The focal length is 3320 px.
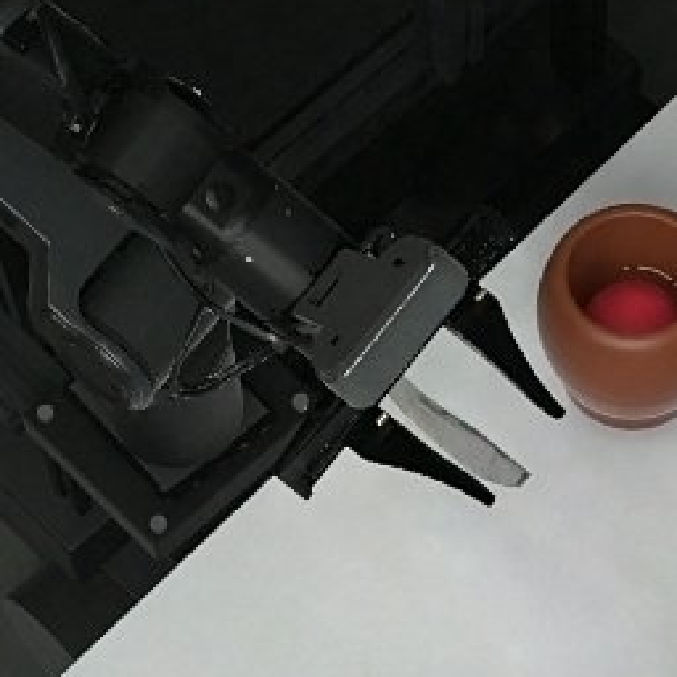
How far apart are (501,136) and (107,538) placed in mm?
427

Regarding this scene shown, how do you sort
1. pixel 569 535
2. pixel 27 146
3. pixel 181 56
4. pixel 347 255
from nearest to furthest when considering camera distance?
pixel 347 255 → pixel 27 146 → pixel 569 535 → pixel 181 56

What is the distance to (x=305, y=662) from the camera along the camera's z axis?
5.792 ft

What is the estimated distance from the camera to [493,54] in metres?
2.414

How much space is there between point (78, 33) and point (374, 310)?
19.7 centimetres

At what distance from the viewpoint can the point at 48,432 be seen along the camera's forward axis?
1820mm

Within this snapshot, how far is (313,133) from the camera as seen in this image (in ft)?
6.449

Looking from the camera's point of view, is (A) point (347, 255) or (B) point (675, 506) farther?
(B) point (675, 506)

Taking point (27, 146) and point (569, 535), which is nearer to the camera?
point (27, 146)

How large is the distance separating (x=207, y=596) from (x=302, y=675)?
7.0cm

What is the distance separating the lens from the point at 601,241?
5.817ft

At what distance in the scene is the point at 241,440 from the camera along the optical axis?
180.2 centimetres

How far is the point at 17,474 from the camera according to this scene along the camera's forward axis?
2.388 metres

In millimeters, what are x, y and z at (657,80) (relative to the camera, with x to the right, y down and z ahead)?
(269, -218, 2804)

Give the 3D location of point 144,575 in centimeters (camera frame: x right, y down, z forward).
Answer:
(-14.0, 17.1, 240.5)

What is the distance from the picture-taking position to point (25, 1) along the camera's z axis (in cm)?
155.3

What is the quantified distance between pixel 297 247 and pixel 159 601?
0.319 meters
